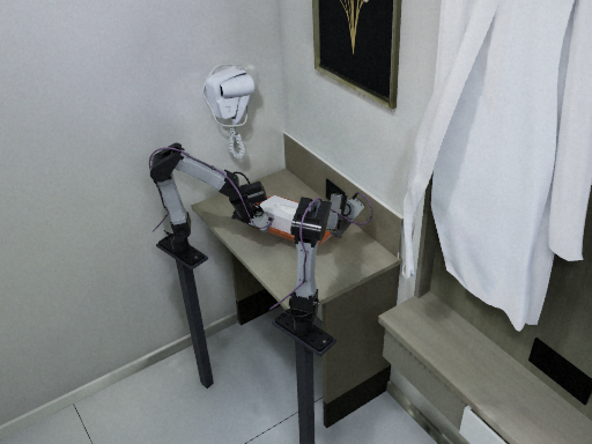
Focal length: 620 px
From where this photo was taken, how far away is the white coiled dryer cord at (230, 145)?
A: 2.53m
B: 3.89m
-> A
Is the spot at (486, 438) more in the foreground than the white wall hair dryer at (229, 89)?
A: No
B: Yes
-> B
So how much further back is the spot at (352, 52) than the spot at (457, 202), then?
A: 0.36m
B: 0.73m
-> A
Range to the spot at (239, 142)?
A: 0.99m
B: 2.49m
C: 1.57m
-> B
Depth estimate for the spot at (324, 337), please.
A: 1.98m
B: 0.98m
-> A
